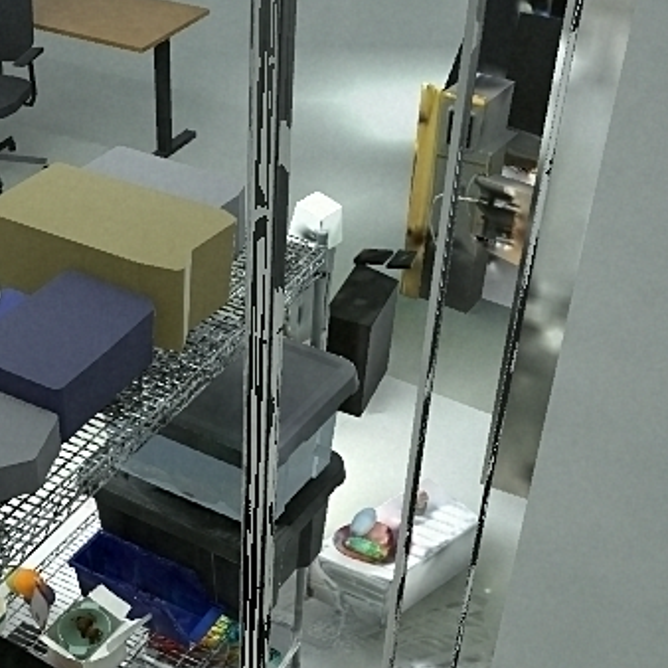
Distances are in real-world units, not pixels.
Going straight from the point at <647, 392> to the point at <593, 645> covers 0.76 metres.
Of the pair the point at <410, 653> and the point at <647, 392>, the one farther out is the point at <410, 653>.
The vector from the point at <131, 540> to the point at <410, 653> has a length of 1.24 metres.
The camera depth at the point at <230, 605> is 2.74 metres.
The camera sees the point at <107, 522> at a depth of 2.82 metres.
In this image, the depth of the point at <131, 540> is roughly 2.82 metres.
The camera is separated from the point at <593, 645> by 2.80 metres.
